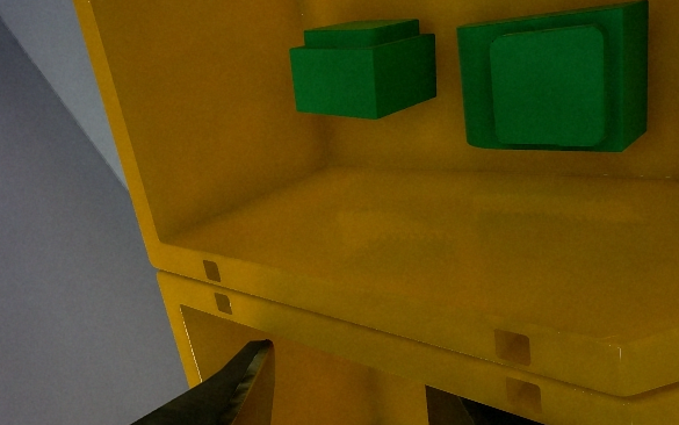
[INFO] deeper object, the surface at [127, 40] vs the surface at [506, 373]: The surface at [127, 40]
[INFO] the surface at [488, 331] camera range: 10.4 centimeters
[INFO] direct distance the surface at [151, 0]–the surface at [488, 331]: 13.1 centimeters
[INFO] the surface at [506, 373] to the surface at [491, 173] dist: 8.6 centimeters
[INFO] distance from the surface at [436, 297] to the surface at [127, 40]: 11.3 centimeters
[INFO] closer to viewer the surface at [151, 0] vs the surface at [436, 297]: The surface at [436, 297]
